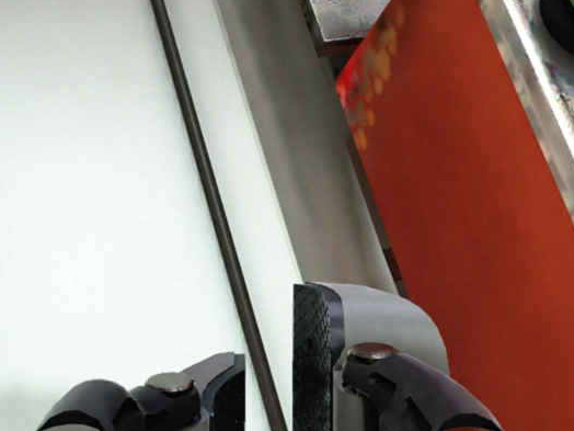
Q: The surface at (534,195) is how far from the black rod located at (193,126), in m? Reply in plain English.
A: The real-world distance between the black rod located at (193,126) and the surface at (534,195) is approximately 0.121 m.
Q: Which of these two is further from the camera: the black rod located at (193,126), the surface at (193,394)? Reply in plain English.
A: Given the black rod located at (193,126) and the surface at (193,394), the farther one from the lens is the black rod located at (193,126).
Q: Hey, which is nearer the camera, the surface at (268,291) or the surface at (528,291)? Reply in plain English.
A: Between the surface at (268,291) and the surface at (528,291), the one more in the foreground is the surface at (528,291).
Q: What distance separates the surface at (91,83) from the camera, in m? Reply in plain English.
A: Relative to the camera, the surface at (91,83) sits at a depth of 0.229 m.
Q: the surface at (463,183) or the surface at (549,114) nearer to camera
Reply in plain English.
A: From the camera's viewpoint, the closer of the surface at (463,183) and the surface at (549,114) is the surface at (549,114).
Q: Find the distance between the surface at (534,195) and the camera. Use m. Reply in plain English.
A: In this image, the depth of the surface at (534,195) is roughly 0.182 m.
